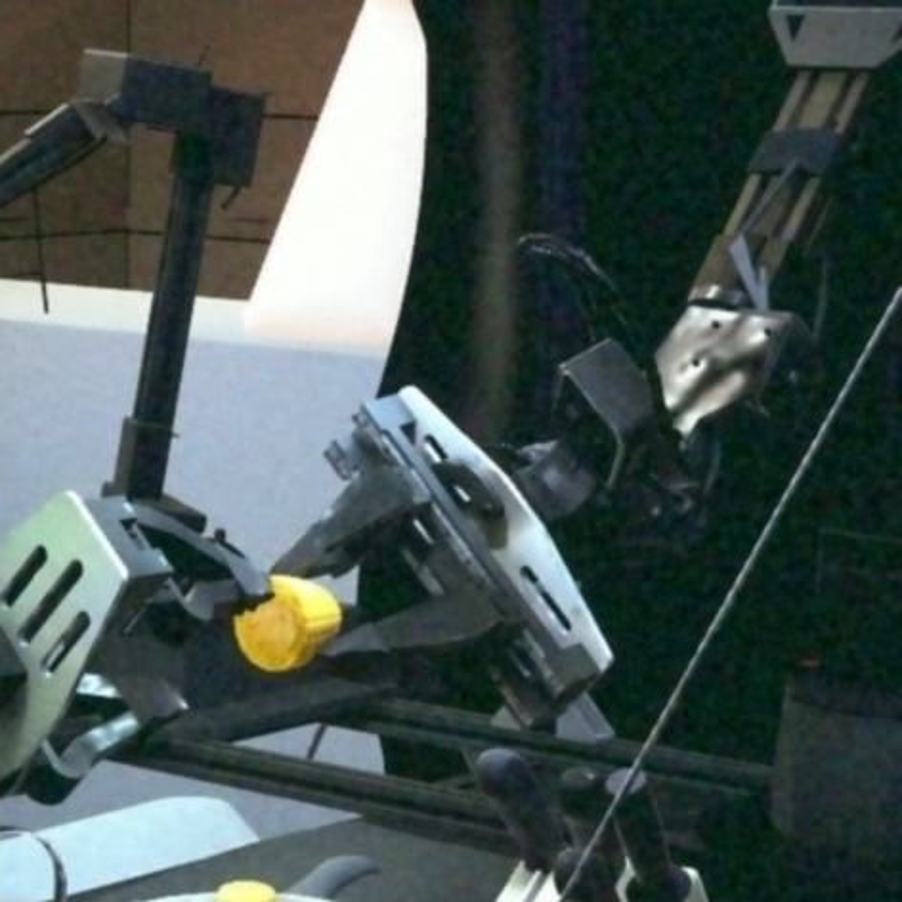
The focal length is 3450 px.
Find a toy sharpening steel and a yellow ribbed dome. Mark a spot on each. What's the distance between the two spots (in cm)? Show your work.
Toy sharpening steel: at (664, 881), depth ≈ 123.6 cm
Yellow ribbed dome: at (299, 602), depth ≈ 135.0 cm
Gap across the image ≈ 16.2 cm
Depth gap = 135.0 - 123.6 = 11.4 cm
Distance = √(gap across the image² + depth gap²) = √(16.2² + 11.4²) = 19.8 cm
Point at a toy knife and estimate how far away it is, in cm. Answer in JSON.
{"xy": [547, 841], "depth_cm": 126.4}
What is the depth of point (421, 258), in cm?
220.2
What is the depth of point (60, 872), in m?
1.548
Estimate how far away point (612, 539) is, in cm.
149.0
